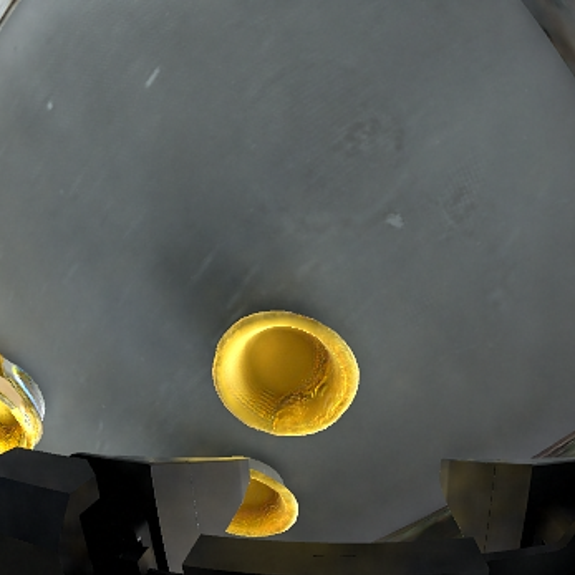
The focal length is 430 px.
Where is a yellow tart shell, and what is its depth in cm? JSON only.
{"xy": [294, 352], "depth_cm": 19.7}
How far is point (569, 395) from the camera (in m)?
0.214
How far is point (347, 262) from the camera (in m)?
0.181
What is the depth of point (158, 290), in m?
0.187
